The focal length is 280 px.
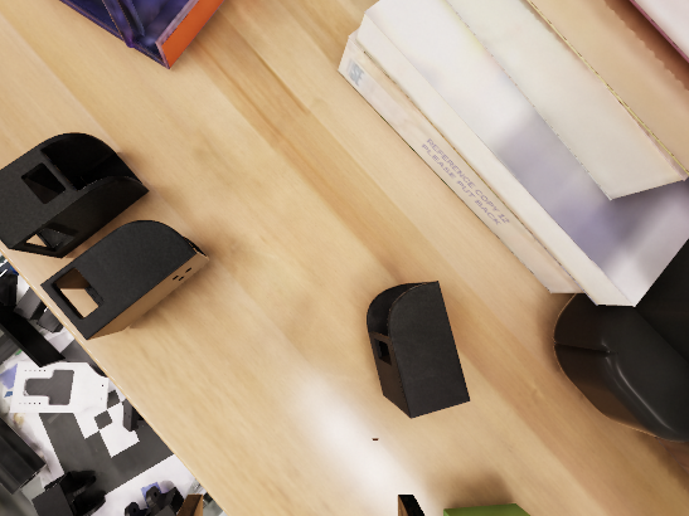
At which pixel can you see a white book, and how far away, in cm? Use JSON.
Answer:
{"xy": [441, 61], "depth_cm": 21.8}

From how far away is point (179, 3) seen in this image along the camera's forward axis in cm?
21.8

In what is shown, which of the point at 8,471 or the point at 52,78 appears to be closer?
the point at 52,78

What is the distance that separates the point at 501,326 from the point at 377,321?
11.4 centimetres

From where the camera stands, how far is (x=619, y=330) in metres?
0.248

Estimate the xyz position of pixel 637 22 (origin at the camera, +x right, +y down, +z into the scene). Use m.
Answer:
(0.141, -0.120, 0.175)

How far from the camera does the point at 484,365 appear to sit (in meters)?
0.266

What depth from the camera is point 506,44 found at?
8.64 inches

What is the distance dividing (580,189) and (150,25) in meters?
0.359

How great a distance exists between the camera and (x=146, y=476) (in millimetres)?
356

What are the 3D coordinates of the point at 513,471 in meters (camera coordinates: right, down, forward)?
(0.126, 0.174, 0.262)

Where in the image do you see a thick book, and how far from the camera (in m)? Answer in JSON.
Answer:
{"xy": [615, 145], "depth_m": 0.219}

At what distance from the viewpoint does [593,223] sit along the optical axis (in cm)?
23.6

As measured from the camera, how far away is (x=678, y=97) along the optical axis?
187 millimetres

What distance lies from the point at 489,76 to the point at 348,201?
13.2 cm

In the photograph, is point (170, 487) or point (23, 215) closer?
point (23, 215)

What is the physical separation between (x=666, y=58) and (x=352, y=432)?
0.289 metres

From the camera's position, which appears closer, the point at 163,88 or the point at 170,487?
the point at 163,88

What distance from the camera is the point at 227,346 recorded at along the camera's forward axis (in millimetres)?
203
